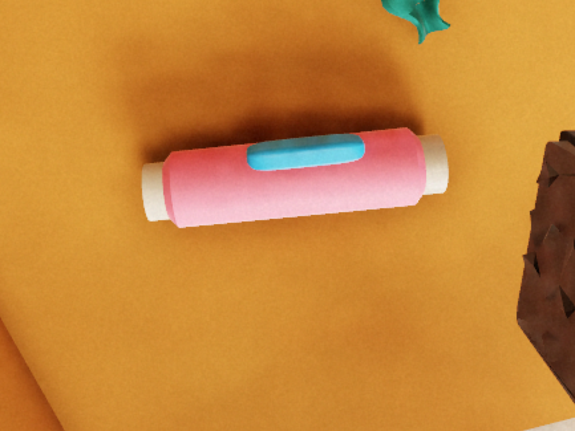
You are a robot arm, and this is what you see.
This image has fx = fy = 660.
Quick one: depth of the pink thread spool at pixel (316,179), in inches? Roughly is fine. It's 5 in away.
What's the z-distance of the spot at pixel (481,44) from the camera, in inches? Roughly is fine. Its depth is about 5 in.
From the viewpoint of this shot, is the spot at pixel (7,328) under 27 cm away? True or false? True
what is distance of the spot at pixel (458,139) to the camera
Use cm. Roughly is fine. Somewhere near 15 cm.
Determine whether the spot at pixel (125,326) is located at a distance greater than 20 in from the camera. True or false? False
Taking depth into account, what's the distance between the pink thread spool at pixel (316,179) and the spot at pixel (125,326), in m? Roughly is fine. My estimate is 0.07 m.
